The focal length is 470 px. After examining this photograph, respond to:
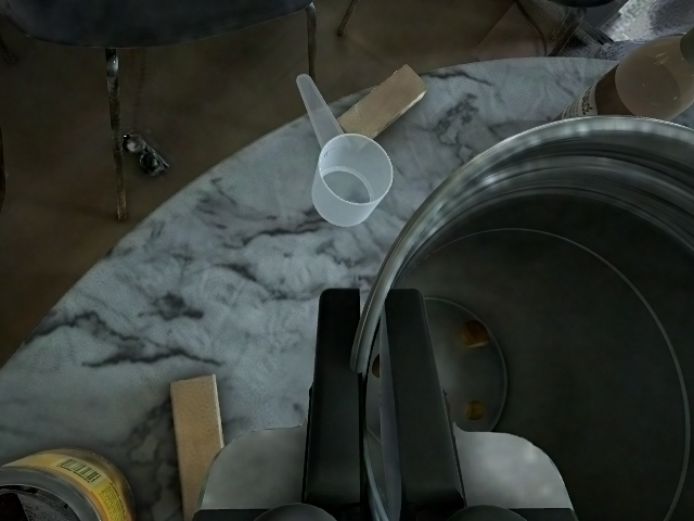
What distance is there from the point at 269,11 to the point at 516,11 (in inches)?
39.13

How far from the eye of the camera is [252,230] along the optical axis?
1.029ft

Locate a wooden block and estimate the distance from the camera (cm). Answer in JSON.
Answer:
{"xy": [365, 118], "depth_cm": 33.2}

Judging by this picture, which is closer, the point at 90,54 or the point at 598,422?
the point at 598,422

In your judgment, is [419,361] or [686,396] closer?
[419,361]

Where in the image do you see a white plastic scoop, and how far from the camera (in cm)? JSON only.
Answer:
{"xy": [355, 189], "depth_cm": 33.3}

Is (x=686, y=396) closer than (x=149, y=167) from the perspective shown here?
Yes

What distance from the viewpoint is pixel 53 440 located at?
0.869 ft

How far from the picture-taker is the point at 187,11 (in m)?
0.670

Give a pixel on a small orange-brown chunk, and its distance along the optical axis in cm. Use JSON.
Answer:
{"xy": [473, 329], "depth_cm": 18.5}

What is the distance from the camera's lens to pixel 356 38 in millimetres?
1246

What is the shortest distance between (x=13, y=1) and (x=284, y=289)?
1.667ft

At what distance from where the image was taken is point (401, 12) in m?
1.294

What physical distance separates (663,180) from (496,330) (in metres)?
0.107

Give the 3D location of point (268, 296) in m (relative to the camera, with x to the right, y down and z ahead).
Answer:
(-0.052, 0.024, 0.306)

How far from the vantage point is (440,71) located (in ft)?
1.221

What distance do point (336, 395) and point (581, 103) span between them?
0.336m

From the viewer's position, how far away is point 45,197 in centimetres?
100.5

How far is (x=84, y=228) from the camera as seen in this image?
100.6 cm

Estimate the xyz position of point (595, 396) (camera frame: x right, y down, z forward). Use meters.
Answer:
(0.075, 0.041, 0.141)
